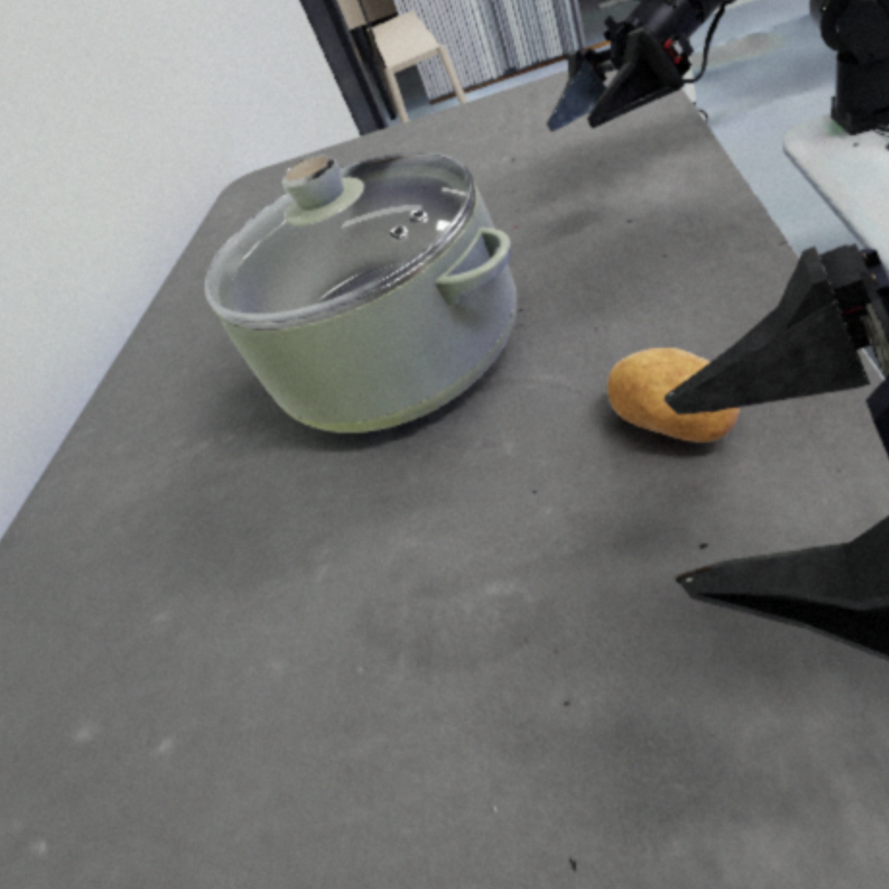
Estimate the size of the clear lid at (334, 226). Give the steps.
Actual size ≈ 23.4 cm
Edge pixels: (204, 292), (461, 164)
Size in pixels = √((461 - 204)² + (292 - 164)²) = 287 px
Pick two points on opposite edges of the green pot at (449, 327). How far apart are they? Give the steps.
Actual size ≈ 22.3 cm
Edge pixels: (264, 387), (510, 270)
Size in pixels = √((510 - 264)² + (387 - 270)²) = 272 px
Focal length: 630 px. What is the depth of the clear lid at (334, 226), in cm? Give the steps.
Distance = focal length × actual size / size in pixels = 630 × 23.4 / 287 = 51.4 cm
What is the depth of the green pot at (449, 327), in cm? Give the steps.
Distance = focal length × actual size / size in pixels = 630 × 22.3 / 272 = 51.7 cm
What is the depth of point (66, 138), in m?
0.80
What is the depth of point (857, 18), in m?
0.57
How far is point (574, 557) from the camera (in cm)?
40.9
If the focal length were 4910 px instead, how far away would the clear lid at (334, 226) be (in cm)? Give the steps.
Distance = focal length × actual size / size in pixels = 4910 × 23.4 / 287 = 400.3 cm
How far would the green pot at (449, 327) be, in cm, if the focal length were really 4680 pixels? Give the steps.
Distance = focal length × actual size / size in pixels = 4680 × 22.3 / 272 = 383.7 cm
